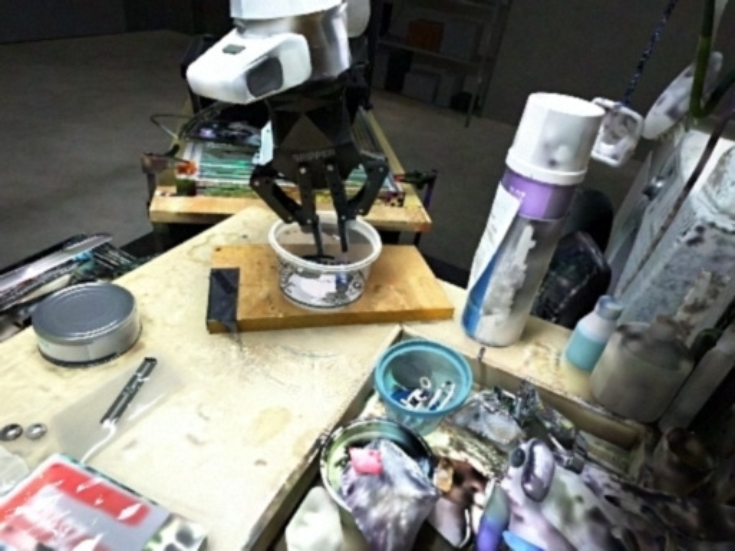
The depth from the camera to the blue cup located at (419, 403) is 408mm.
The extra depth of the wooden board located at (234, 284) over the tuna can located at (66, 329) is 104mm.
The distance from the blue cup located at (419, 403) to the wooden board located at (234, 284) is 243mm.
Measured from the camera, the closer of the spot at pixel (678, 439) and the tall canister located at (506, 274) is the spot at pixel (678, 439).
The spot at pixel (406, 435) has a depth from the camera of 375mm.
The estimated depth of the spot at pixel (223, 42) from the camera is 370mm.
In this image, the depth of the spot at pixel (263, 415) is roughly 414mm.
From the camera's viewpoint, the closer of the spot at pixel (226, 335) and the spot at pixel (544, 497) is the spot at pixel (544, 497).
